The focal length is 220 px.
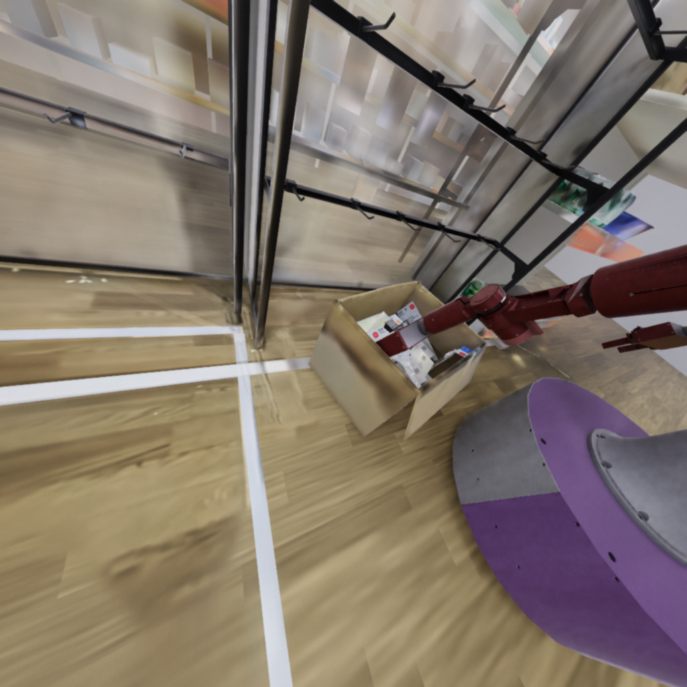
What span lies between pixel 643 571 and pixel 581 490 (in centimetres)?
11.5

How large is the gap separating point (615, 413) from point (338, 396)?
81.5cm

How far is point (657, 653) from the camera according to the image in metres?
0.331

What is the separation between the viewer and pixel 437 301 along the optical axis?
2.446 feet

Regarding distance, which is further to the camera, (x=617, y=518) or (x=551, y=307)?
(x=617, y=518)

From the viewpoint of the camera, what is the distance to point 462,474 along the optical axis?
0.604 metres

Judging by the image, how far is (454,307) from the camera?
0.402m

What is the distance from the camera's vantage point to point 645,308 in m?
0.218

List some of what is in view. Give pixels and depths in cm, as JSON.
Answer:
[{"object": "brown cardboard box", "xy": [342, 343], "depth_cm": 58.0}]

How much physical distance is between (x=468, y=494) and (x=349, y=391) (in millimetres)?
400

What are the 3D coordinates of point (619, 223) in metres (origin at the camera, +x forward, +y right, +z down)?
(0.929, 1.154, -0.500)

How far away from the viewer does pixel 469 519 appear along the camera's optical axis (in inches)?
22.01

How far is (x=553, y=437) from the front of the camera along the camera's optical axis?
0.493 m

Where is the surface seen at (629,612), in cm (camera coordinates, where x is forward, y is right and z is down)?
(33.9, 43.6, 41.1)

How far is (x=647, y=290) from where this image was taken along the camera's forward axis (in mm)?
210

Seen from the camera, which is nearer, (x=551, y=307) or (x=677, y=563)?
(x=551, y=307)

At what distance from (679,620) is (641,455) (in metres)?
0.243
